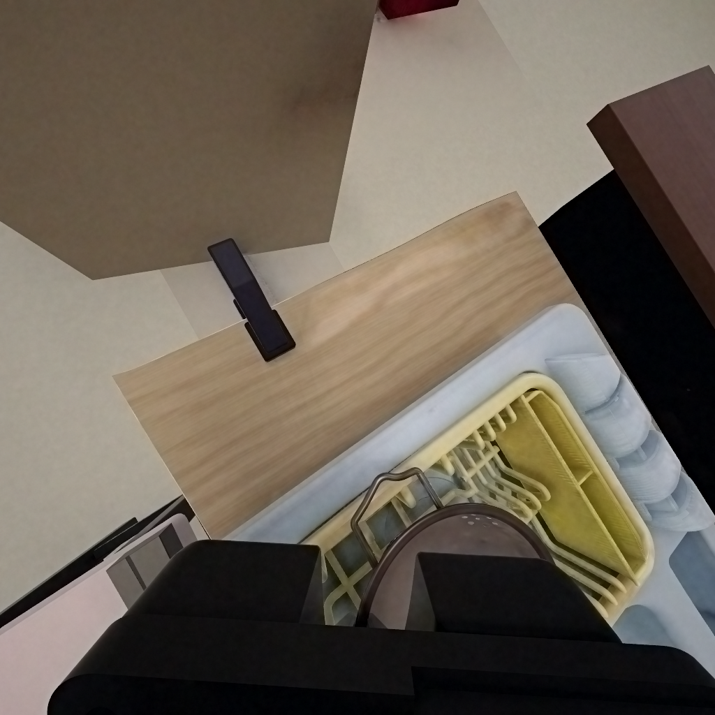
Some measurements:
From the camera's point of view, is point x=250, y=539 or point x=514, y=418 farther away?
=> Point x=514, y=418 is more distant.
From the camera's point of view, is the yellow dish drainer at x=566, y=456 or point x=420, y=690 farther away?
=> The yellow dish drainer at x=566, y=456 is more distant.
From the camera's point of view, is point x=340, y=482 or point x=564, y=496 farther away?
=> Point x=564, y=496 is more distant.
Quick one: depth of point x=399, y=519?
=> Roughly 19.2 centimeters.
